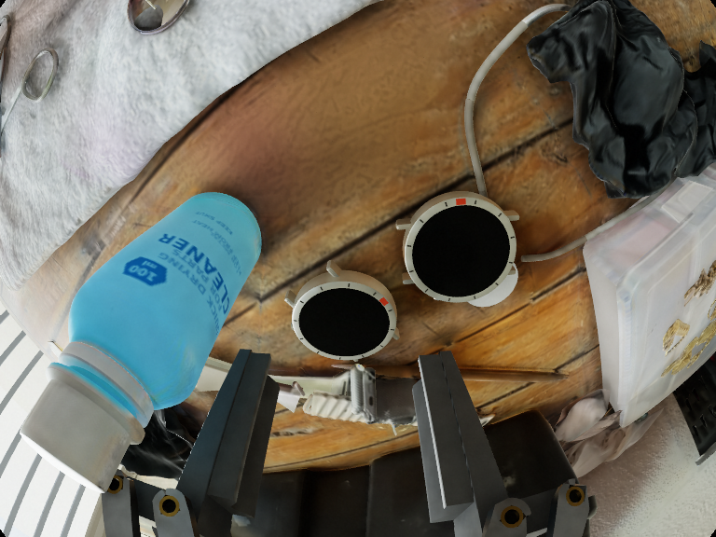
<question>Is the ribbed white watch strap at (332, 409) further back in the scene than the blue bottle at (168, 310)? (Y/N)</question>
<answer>Y</answer>
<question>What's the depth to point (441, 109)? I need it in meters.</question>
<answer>0.096 meters</answer>
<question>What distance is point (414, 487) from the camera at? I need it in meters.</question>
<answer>0.184 meters</answer>
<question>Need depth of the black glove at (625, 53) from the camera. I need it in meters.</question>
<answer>0.058 meters</answer>
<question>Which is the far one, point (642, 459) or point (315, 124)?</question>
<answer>Point (642, 459)</answer>
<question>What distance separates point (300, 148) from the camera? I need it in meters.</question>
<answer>0.104 meters</answer>
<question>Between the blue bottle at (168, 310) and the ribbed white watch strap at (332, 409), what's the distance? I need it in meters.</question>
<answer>0.138 meters</answer>
